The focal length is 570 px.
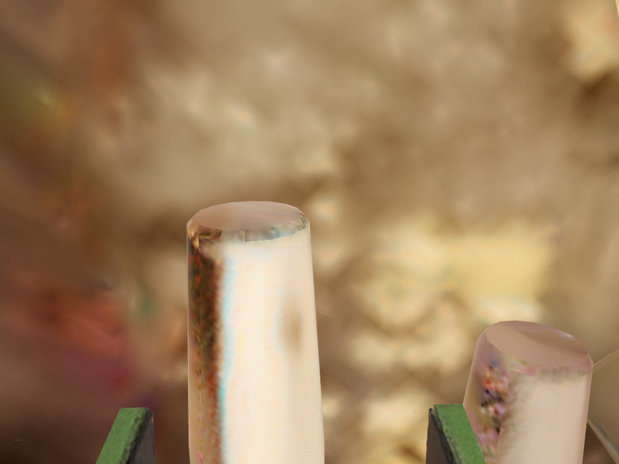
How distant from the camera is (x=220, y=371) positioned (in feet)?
0.503

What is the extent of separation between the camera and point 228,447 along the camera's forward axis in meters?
0.159

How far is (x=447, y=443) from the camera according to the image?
0.131 metres

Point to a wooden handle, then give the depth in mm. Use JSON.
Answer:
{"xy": [277, 409], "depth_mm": 157}

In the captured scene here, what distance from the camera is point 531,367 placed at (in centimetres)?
16.4

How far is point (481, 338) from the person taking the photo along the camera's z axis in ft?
0.593

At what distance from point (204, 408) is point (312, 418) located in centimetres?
3.2

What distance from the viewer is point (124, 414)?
0.141 metres

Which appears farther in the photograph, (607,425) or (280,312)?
(607,425)

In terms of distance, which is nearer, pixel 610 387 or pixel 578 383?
pixel 578 383

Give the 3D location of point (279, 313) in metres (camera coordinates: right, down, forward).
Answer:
(-0.008, 0.022, 0.150)

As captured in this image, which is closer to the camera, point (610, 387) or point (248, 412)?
point (248, 412)

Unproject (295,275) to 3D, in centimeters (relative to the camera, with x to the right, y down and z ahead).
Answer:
(-0.4, 1.2, 15.1)

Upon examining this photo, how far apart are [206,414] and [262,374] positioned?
2.2 cm

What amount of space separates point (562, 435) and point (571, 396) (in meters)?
0.013

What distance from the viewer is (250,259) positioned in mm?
144

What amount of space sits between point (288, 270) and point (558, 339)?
0.092 meters

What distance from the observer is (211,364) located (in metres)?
0.155
